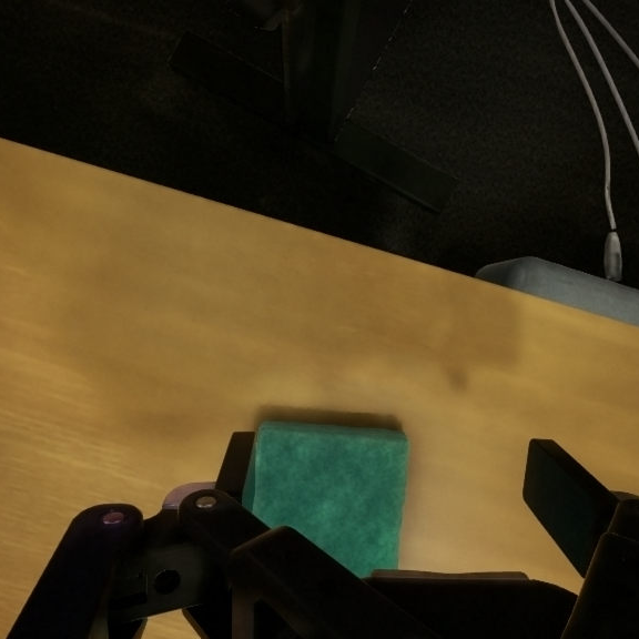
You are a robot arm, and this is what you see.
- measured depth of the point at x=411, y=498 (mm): 214
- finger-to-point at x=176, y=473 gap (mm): 95
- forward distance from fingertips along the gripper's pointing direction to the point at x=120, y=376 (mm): 47
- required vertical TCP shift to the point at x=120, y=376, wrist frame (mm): up by 9
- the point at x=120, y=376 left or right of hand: left
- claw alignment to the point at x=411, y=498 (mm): right by 19 and down by 44
